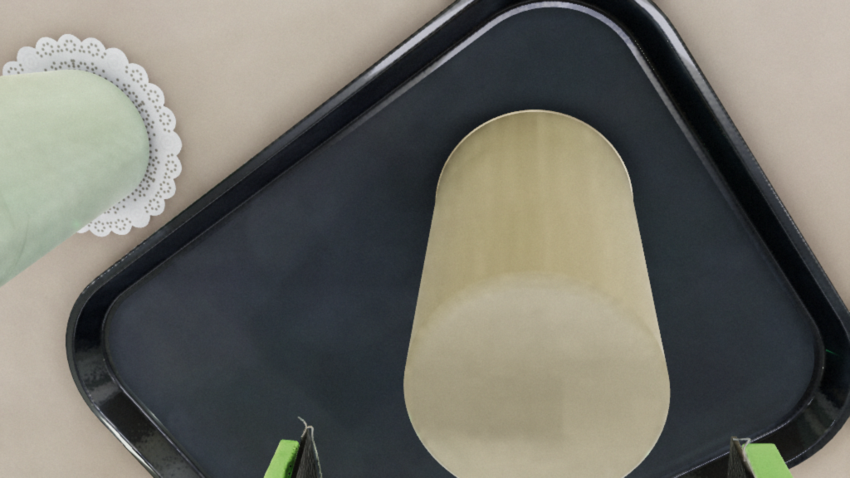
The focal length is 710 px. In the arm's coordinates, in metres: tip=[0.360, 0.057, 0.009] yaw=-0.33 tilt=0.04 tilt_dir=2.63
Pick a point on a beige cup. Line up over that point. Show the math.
Beige cup: pixel (555, 392)
Where the gripper would land: (517, 406)
Error right in the image ≈ 0.009 m
Error up in the image ≈ 0.004 m
Image right, in the arm's axes = (cos(yaw), sin(yaw)) = (cos(-0.33), sin(-0.33)) = (0.946, -0.324)
Image up, in the arm's axes = (-sin(yaw), cos(yaw)) = (0.324, 0.946)
Move = error right × image right + error up × image up = 0.009 × (0.946, -0.324) + 0.004 × (0.324, 0.946) = (0.010, 0.001) m
New position = tip + move = (0.360, 0.057) + (0.010, 0.001) = (0.370, 0.058) m
Distance to move = √(0.010² + 0.001²) = 0.010 m
Lined up to begin with (within 0.02 m)? 0.010 < 0.02, so yes
